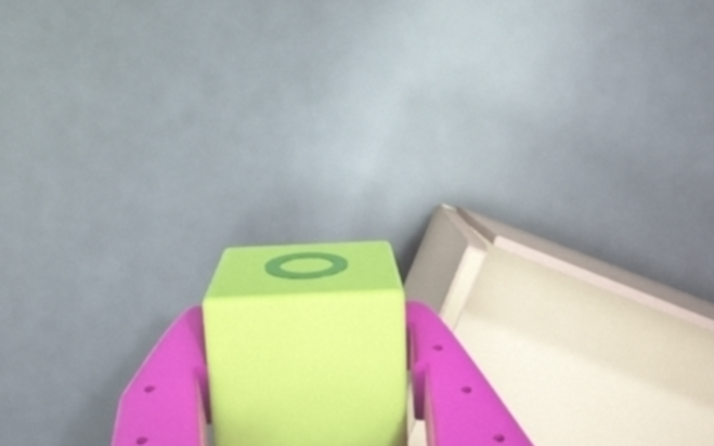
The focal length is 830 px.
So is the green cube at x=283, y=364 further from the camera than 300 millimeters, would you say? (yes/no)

no

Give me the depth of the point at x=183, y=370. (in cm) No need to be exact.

13 centimeters

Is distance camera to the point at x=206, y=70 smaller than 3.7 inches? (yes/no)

no

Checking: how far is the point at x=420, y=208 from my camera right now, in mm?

233 millimeters

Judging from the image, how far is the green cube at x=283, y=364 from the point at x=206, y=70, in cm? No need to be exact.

12 centimeters

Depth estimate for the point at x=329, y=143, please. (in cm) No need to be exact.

23 centimeters

